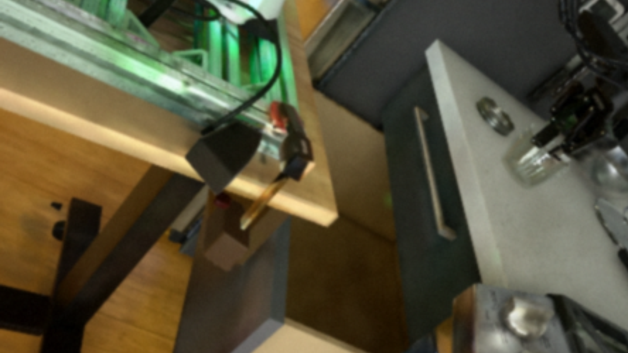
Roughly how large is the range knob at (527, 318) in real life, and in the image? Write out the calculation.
True size: about 5.4 cm
Opposite edges: (503, 306), (545, 327)
Size in pixels = sqrt((545 - 503)^2 + (327 - 306)^2) = 47 px
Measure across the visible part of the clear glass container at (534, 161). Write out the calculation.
True size: about 7.9 cm
Opposite edges: (516, 136), (549, 181)
Size in pixels = sqrt((549 - 516)^2 + (181 - 136)^2) = 56 px
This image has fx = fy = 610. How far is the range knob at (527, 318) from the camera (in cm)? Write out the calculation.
Depth = focal length * true size / size in pixels = 610 * 5.4 / 47 = 70.1 cm
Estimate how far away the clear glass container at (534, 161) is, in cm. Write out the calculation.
Depth = focal length * true size / size in pixels = 610 * 7.9 / 56 = 86.1 cm
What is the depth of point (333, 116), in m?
1.340
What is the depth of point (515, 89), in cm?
135.9
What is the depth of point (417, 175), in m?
1.106
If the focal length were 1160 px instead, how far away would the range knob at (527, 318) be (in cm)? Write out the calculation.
Depth = focal length * true size / size in pixels = 1160 * 5.4 / 47 = 133.3 cm
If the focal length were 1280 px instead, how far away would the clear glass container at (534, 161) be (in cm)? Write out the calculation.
Depth = focal length * true size / size in pixels = 1280 * 7.9 / 56 = 180.6 cm
